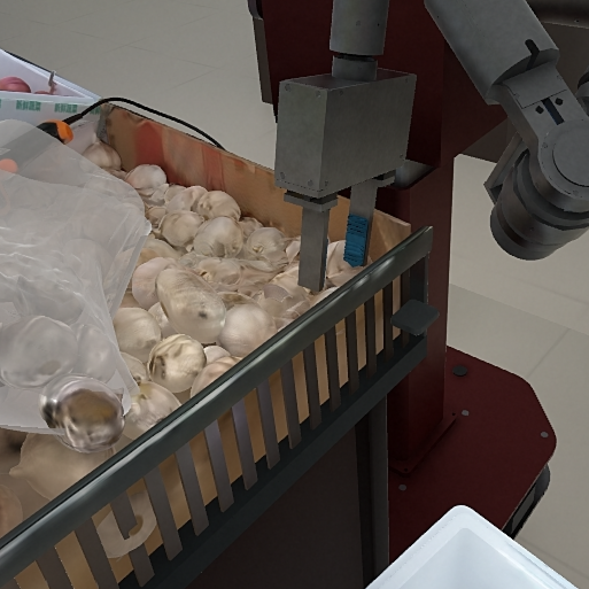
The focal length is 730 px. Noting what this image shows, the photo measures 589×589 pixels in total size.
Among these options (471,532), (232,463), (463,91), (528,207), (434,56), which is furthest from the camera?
(463,91)

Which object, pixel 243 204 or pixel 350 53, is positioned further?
pixel 243 204

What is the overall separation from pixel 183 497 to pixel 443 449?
782 millimetres

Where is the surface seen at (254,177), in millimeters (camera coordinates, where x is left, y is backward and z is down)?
(45, -816, -131)

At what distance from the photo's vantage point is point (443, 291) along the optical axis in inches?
44.31

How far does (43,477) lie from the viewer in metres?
0.52

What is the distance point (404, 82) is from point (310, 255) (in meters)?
0.17

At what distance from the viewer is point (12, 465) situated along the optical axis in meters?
0.56

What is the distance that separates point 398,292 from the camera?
0.72m

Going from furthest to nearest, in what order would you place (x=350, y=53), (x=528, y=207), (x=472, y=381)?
(x=472, y=381) > (x=350, y=53) > (x=528, y=207)

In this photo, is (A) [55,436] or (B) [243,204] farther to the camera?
(B) [243,204]

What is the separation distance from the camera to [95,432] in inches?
19.47

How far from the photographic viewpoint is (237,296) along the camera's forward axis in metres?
0.69

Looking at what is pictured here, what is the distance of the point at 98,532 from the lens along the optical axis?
0.51m

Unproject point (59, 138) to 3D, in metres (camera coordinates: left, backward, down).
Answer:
(0.287, -0.898, -0.191)

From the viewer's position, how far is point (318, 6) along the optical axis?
0.85 metres

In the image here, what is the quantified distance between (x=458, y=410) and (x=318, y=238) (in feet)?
2.71

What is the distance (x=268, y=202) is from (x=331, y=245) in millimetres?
119

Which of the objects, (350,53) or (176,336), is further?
(176,336)

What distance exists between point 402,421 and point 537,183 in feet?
2.47

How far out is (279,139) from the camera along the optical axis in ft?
1.85

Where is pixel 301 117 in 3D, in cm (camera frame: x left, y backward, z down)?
(-0.5, -54.6, -13.3)

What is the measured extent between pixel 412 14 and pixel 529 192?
1.157 feet
